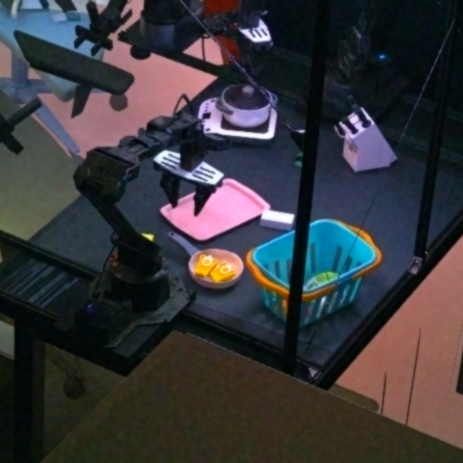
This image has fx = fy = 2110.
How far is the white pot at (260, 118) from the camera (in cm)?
501.6
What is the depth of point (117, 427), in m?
2.610
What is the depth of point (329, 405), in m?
2.673
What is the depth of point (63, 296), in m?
4.478
